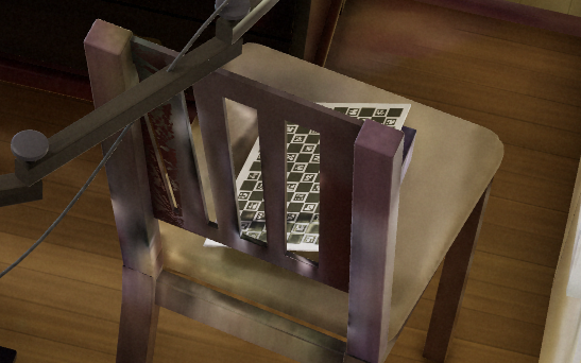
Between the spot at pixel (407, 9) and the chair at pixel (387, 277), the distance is 1.29 metres.
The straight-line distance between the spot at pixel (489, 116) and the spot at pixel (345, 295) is 0.92 metres.
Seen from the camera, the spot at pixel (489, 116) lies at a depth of 3.39 metres.
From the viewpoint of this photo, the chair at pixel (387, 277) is 2.30 metres away.
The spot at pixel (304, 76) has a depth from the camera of 2.76 metres.
